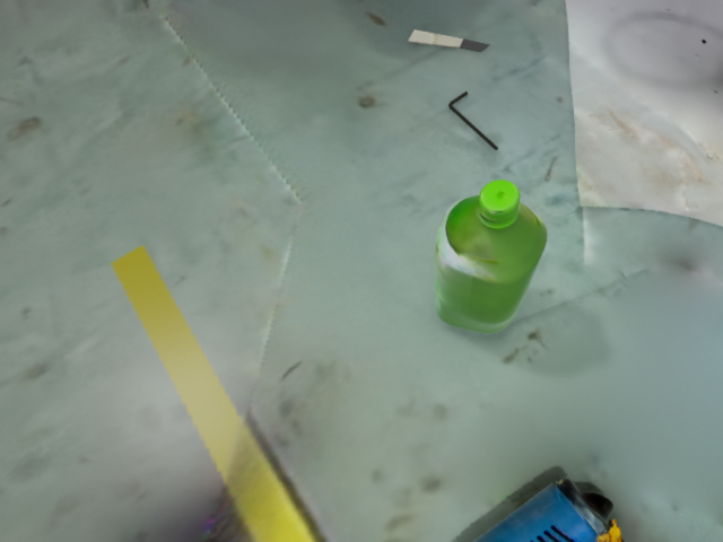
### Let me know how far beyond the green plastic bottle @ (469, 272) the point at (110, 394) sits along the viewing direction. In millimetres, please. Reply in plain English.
Along the optical axis, the point at (110, 394) is offset behind the green plastic bottle @ (469, 272) by 148 mm.

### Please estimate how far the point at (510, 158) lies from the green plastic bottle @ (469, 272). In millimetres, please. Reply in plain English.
The point at (510, 158) and the green plastic bottle @ (469, 272) sit about 273 mm from each other.

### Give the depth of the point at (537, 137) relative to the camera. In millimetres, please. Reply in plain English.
The z-distance from the camera to the point at (537, 137) is 734 mm.

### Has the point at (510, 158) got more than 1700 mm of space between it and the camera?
Nope.

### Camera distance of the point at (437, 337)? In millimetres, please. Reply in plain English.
The point at (437, 337) lies at roughly 639 mm from the camera.

